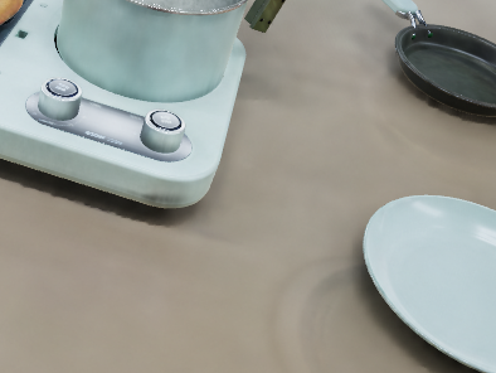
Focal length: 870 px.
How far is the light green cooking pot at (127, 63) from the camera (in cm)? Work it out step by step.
Physical size ≈ 14.8 cm
Edges: (61, 11), (227, 62)
Apparent size = √((227 - 61)² + (62 - 11)²) = 174 px
Depth = focal length × physical size / apparent size = 870 × 14.8 / 174 = 74.0 cm
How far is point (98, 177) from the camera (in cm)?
67.4
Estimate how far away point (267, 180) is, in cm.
77.2
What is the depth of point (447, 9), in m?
1.14
